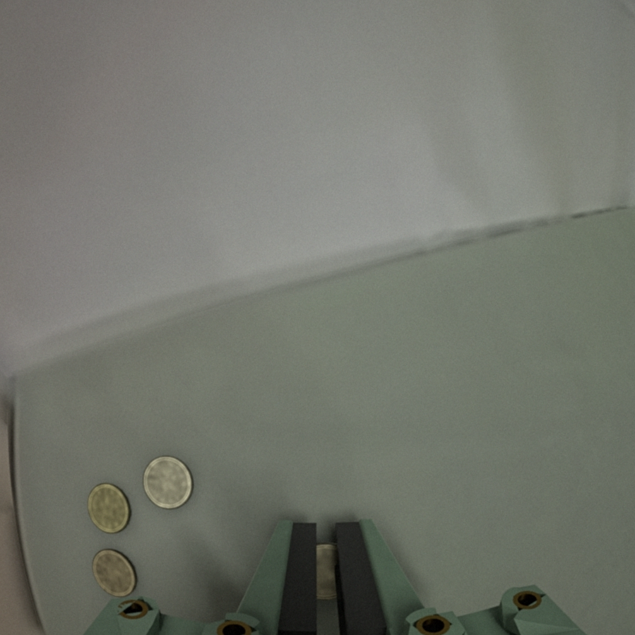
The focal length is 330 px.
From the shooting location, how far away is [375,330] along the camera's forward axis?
0.15 meters

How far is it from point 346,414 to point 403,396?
2.5 centimetres

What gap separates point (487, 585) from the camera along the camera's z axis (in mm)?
94

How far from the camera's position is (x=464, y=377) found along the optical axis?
138 millimetres

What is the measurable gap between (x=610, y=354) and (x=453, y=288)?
11.2 cm

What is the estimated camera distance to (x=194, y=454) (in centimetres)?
12.1

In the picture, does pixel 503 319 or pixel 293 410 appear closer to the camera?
pixel 293 410

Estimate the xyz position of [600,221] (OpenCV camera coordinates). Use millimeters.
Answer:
(237, -80, 199)

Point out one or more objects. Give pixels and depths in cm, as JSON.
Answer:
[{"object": "silver disc", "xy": [165, 493], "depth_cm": 11.0}, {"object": "bronze coin", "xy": [117, 564], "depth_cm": 9.3}]

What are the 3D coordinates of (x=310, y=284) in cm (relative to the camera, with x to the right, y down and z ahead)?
(-0.3, -1.6, 16.0)

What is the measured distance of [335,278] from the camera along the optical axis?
16.2cm

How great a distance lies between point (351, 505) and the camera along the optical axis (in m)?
0.11

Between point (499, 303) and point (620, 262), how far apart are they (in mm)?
143

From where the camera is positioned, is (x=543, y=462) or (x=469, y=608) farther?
(x=543, y=462)

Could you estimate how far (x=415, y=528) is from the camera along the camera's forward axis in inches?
4.26

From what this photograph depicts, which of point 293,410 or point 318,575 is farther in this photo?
point 293,410

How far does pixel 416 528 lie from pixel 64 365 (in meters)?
0.18

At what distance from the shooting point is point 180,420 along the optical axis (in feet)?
0.42
